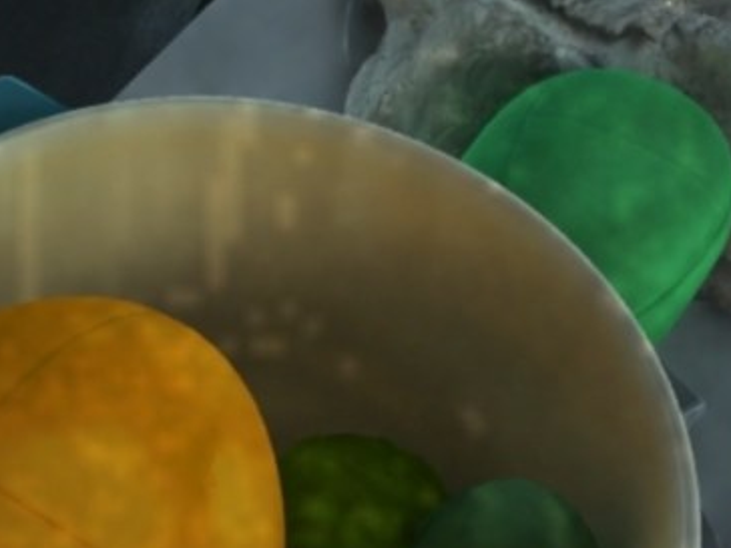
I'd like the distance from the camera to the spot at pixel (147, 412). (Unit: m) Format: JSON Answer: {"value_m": 0.156}
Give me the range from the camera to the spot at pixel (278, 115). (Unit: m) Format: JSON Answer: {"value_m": 0.205}
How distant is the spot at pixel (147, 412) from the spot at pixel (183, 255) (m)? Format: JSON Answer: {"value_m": 0.076}
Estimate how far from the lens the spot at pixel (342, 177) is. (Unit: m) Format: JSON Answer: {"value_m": 0.213}
